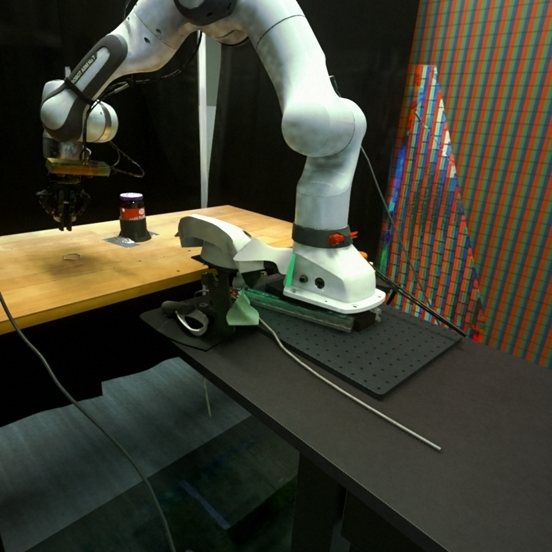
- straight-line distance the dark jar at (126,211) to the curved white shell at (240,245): 70 centimetres
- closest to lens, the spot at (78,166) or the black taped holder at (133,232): The spot at (78,166)
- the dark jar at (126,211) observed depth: 127 centimetres
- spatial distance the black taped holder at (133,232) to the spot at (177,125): 77 centimetres
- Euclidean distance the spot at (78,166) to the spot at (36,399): 124 centimetres
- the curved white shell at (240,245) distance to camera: 71 centimetres
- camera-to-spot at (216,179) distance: 194 centimetres
